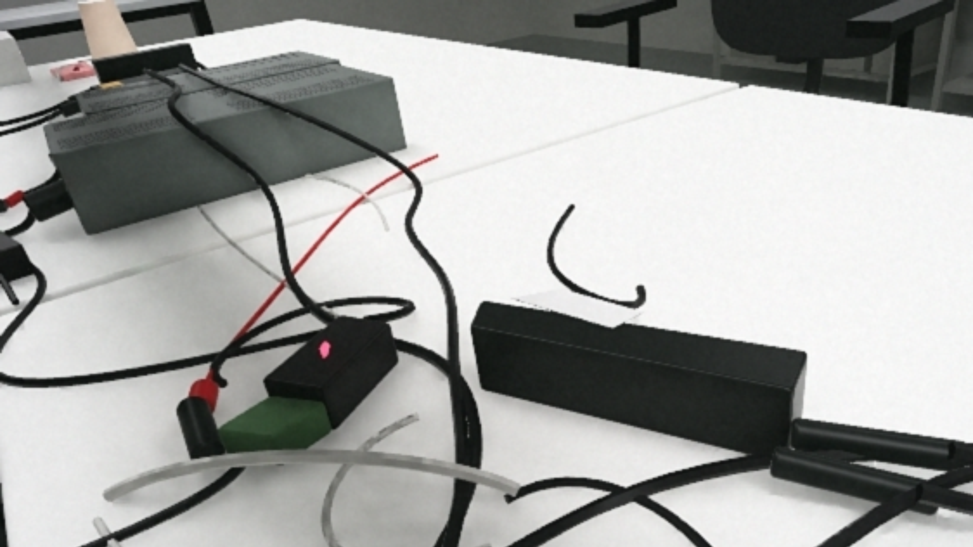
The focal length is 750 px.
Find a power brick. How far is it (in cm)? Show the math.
Position in the image: (527, 348)
Opposite edges: (471, 327), (802, 407)
Apparent size = √((802 − 471)² + (407 − 327)²) = 341 px
Real size ≈ 12.3 cm
Depth = focal length × real size / apparent size = 750 × 12.3 / 341 = 27.1 cm
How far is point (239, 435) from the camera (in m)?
0.268
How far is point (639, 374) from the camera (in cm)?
25.6
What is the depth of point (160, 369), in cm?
33.8
